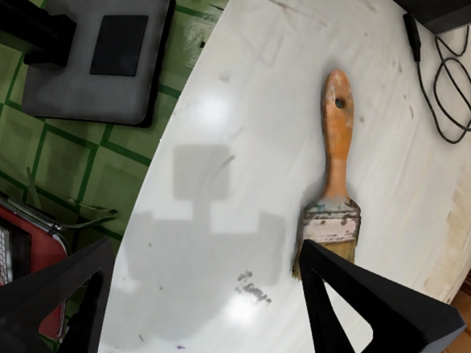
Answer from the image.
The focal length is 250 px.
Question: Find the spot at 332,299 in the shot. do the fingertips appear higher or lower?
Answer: Higher

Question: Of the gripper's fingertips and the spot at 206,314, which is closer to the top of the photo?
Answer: The gripper's fingertips

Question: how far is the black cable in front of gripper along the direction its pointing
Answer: Approx. 0.149 meters

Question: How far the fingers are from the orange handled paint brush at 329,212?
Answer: Approx. 0.144 meters

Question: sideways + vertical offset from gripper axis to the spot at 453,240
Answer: Right 0.348 meters / down 0.099 meters

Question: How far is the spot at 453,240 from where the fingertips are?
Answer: Approx. 0.372 meters

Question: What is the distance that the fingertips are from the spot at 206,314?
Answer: Approx. 0.170 meters

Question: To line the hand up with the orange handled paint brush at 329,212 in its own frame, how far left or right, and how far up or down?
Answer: Right 0.108 meters / down 0.039 meters

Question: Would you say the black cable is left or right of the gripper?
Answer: Right

